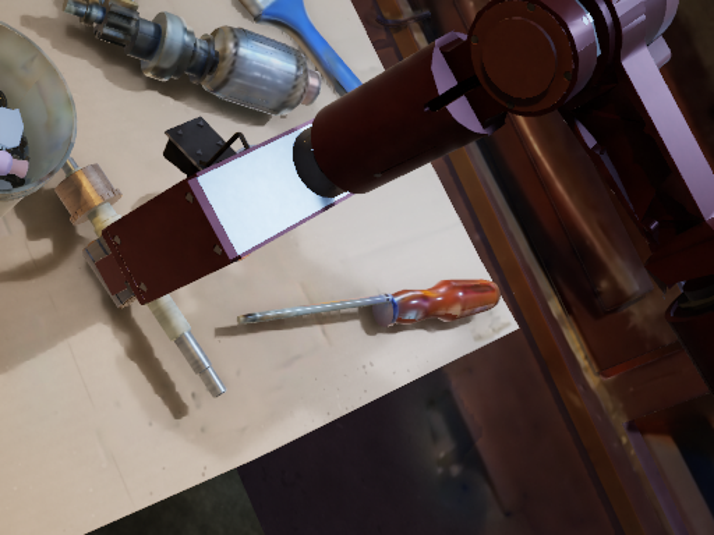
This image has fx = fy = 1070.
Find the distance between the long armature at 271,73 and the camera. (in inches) 30.2 in
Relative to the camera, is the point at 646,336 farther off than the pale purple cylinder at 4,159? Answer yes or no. Yes
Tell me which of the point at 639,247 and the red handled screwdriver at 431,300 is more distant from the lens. The point at 639,247
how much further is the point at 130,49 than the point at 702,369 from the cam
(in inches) 10.2 in
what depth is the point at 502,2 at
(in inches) 16.8 in
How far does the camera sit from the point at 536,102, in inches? 17.2 in
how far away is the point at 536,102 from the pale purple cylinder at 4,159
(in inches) 12.7 in
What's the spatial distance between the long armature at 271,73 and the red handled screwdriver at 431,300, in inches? 8.1 in
